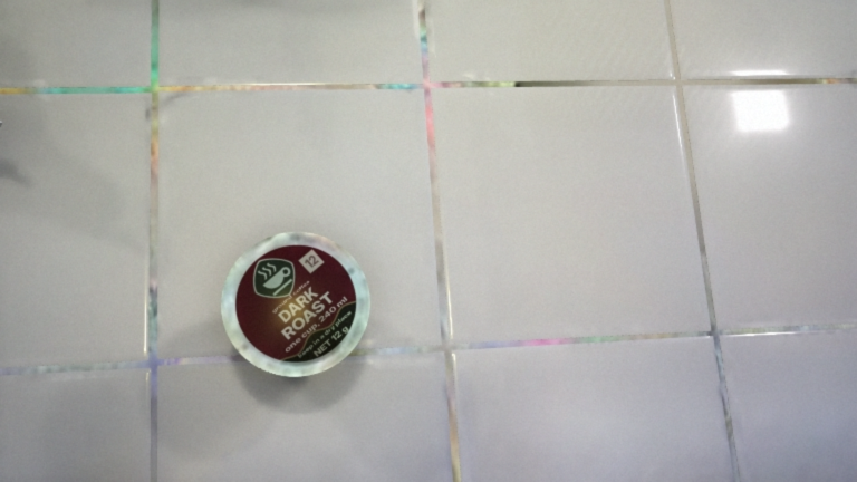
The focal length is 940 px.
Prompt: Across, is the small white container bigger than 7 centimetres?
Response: no

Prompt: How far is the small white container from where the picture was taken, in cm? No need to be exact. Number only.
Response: 32

